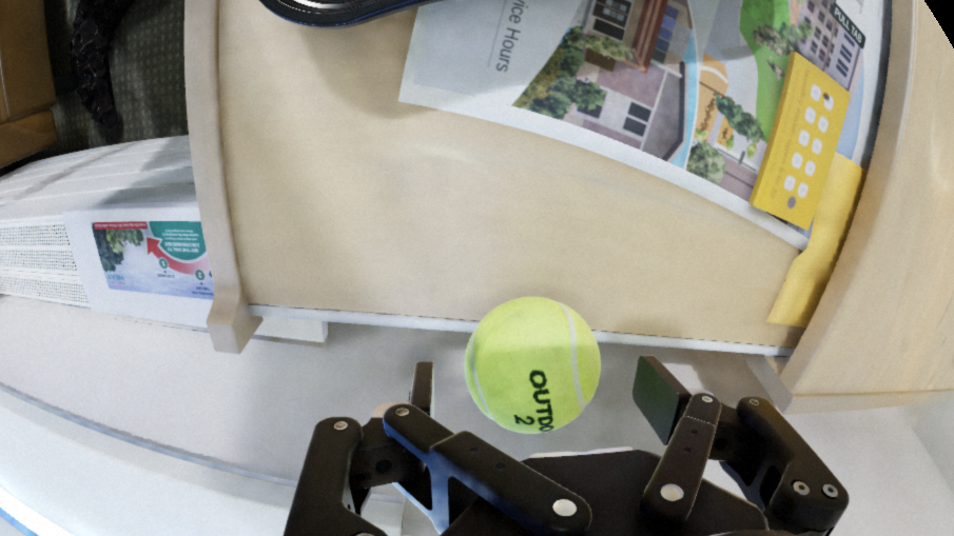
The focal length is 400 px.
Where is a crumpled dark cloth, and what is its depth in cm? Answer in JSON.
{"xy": [94, 71], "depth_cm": 62.3}
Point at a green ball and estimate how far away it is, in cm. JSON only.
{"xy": [534, 383], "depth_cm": 15.9}
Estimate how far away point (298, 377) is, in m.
0.315
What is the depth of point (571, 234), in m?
0.187
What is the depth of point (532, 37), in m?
0.132
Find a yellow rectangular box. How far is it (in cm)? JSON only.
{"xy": [804, 161], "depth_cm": 13.7}
